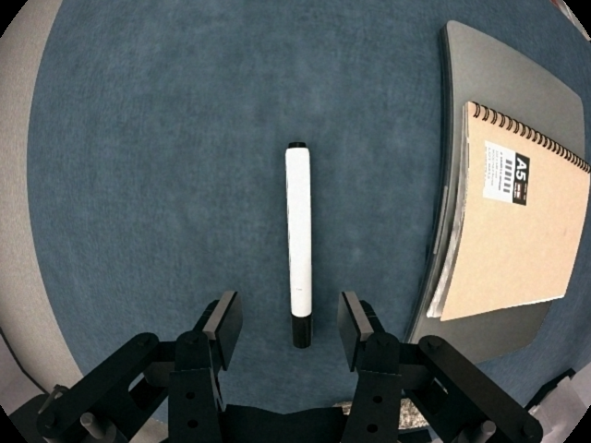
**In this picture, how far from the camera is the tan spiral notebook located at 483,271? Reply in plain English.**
Close to 0.131 m.

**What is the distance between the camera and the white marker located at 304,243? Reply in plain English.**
It's 0.146 m away.

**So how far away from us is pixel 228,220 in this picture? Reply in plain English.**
0.160 m.

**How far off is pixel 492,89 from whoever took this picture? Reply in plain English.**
It's roughly 0.114 m from the lens.

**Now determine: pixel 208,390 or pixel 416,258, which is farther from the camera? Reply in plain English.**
Pixel 416,258 is deeper.

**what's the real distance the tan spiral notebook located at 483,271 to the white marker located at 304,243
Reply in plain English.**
I get 0.131 m.

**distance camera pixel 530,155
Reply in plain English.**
Pixel 530,155 sits about 0.115 m away.

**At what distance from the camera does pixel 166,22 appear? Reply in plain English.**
Depth: 0.125 m.

